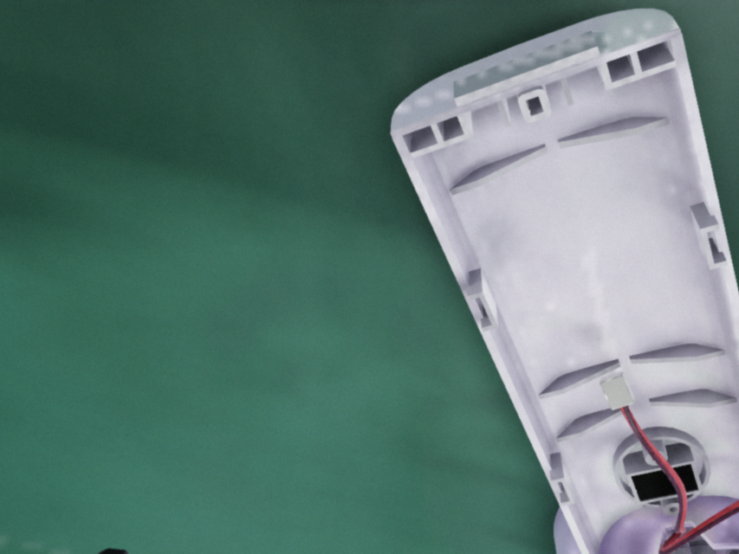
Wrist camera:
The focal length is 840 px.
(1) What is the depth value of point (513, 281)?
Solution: ~5.9 in
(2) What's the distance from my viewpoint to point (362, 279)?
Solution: ~6.8 in
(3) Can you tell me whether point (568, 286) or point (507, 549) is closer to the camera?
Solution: Point (568, 286)
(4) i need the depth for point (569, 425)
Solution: ~6.6 in
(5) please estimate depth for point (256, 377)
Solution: ~7.6 in
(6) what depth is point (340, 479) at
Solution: ~8.4 in
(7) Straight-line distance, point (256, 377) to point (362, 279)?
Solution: ~1.5 in
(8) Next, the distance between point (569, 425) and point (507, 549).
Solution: ~2.8 in
